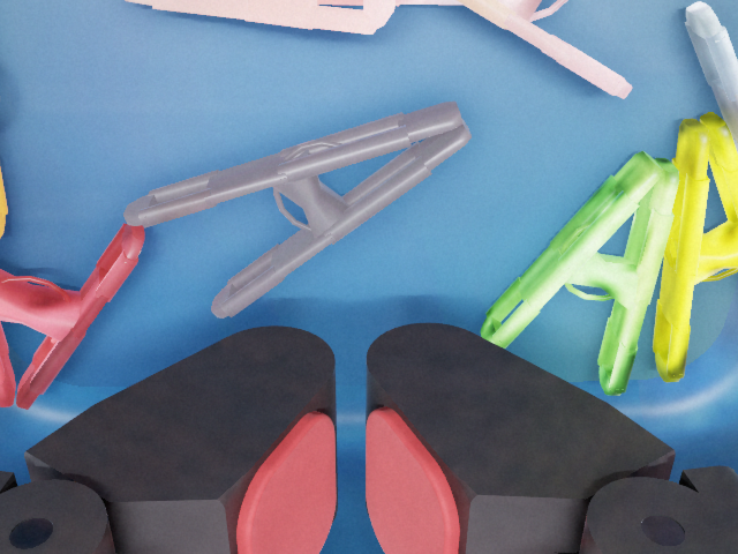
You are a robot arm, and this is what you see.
**What depth would a depth sensor at the camera report for the surface at (142, 184)?
(A) 18.2 cm (B) 35.9 cm (C) 9.2 cm (D) 70.7 cm**
A

**Of the pink clothespin at (562, 51) and the yellow clothespin at (686, 263), which one is farther from the camera?
(A) the pink clothespin (B) the yellow clothespin**
B

**The green clothespin at (644, 191) is how far from the camera?
(A) 5.2 cm (B) 9.4 cm (C) 2.9 cm (D) 17.1 cm**
D

